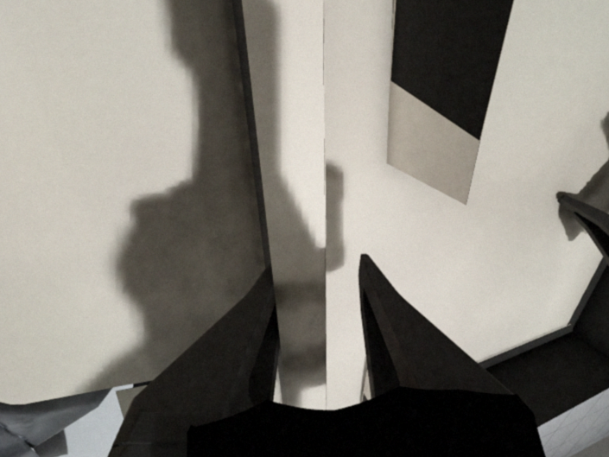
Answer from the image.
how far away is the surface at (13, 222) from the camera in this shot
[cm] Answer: 12.6 cm
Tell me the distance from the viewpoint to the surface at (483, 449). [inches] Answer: 0.5 in
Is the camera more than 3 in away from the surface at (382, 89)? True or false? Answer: true
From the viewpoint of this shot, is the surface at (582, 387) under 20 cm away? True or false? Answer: false
